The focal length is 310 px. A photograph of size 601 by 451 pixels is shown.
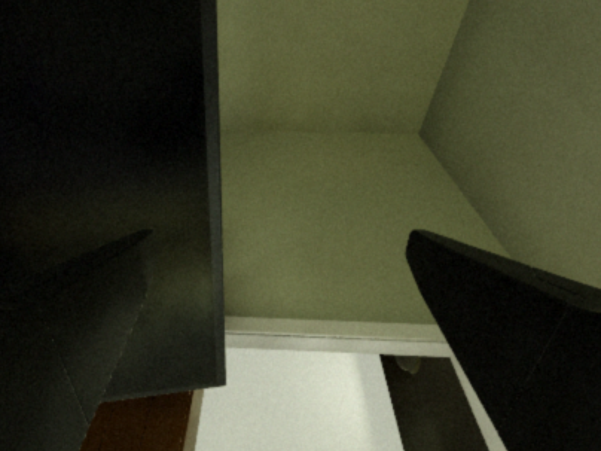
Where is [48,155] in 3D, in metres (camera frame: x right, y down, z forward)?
(-0.154, -0.042, 0.166)

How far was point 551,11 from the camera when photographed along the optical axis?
4.730ft

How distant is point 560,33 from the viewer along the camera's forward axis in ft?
4.583

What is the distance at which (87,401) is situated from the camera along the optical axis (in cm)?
6.4

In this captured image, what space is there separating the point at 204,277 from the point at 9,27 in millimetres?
185

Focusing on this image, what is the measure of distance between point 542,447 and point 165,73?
210mm

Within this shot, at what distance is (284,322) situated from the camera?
1138 mm

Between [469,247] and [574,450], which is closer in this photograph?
[574,450]

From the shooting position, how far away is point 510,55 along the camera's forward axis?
1638 mm

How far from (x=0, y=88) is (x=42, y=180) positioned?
0.052m

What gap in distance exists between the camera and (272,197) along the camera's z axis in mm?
1725

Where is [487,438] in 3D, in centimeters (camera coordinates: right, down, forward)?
(55.4, 66.4, 104.9)

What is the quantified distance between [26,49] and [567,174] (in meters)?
1.620

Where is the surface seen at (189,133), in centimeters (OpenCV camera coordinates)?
(-7.3, -5.8, 18.8)

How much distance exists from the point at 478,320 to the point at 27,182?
0.766 feet

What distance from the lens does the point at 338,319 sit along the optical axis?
119.5cm

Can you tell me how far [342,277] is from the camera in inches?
53.21

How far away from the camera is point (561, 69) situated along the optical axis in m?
1.381

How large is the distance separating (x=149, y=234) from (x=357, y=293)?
1261 millimetres
